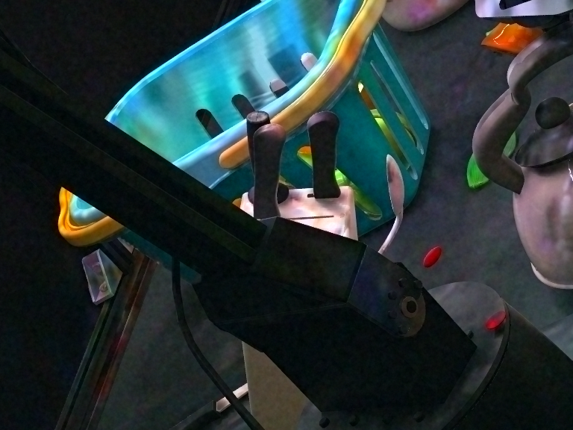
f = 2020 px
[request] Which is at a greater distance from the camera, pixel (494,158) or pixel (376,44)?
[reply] pixel (376,44)
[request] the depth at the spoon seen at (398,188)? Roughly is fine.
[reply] about 117 centimetres
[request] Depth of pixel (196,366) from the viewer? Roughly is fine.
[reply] about 139 centimetres
